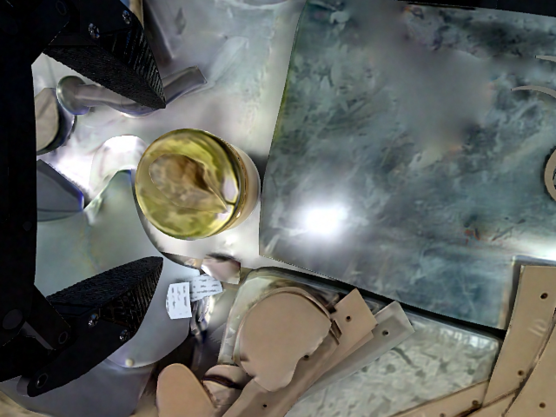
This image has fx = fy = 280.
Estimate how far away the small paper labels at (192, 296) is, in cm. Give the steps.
True span ≈ 5.7 cm
Endpoints: (166, 305), (222, 287)
Apparent span = √((222 - 166)² + (305 - 287)²) = 59 px
Distance from the camera = focal length × true span / apparent span = 280 × 5.7 / 59 = 27.1 cm
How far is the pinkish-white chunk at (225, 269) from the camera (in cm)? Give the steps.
True span ≈ 4.0 cm
Endpoints: (202, 262), (239, 274)
Apparent span = √((239 - 202)² + (274 - 262)²) = 39 px
Distance from the camera = focal length × true span / apparent span = 280 × 4.0 / 39 = 28.7 cm
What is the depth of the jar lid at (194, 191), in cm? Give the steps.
True span ≈ 8.3 cm
Endpoints: (165, 133), (215, 234)
Apparent span = √((215 - 165)² + (234 - 133)²) = 113 px
Distance from the camera = focal length × true span / apparent span = 280 × 8.3 / 113 = 20.6 cm
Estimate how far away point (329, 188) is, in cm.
25.0
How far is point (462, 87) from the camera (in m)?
0.235
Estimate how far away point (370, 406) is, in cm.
25.2
